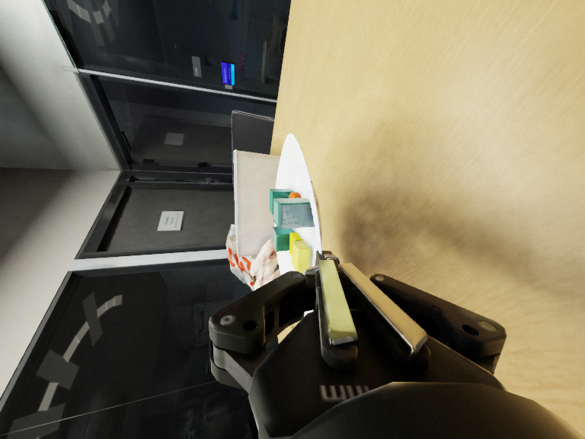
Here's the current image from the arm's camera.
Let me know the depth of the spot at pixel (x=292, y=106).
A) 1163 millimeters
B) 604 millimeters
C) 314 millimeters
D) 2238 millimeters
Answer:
B
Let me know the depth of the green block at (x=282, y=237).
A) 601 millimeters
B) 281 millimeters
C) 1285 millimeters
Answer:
B
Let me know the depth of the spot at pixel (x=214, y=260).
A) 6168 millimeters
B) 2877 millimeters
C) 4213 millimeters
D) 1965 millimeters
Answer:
D
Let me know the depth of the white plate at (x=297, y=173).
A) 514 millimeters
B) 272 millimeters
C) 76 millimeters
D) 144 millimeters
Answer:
B
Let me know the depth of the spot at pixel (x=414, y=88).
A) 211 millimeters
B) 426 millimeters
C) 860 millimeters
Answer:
A
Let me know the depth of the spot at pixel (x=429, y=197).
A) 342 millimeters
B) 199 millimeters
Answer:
B
